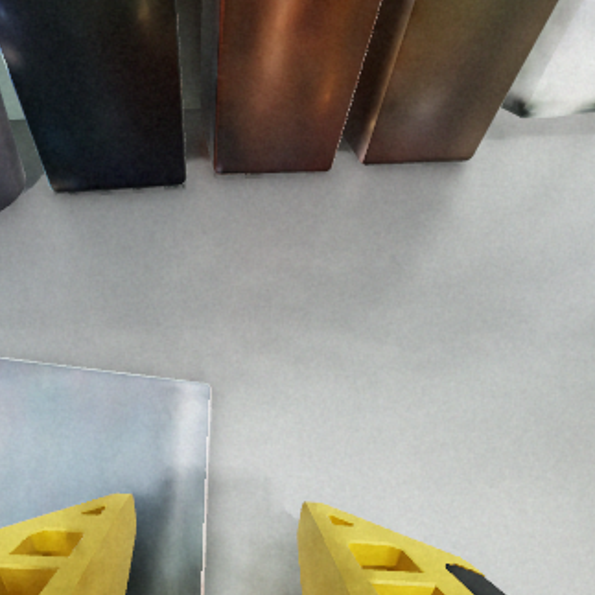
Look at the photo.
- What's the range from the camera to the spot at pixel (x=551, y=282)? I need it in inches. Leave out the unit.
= 9.6
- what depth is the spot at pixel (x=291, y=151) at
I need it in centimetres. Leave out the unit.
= 28.7
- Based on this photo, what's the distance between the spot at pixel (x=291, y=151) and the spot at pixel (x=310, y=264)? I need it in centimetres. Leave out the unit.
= 10.1
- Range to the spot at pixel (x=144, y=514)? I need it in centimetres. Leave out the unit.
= 9.4
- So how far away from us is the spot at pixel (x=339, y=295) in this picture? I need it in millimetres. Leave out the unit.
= 206
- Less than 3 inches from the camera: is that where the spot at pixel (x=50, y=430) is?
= no
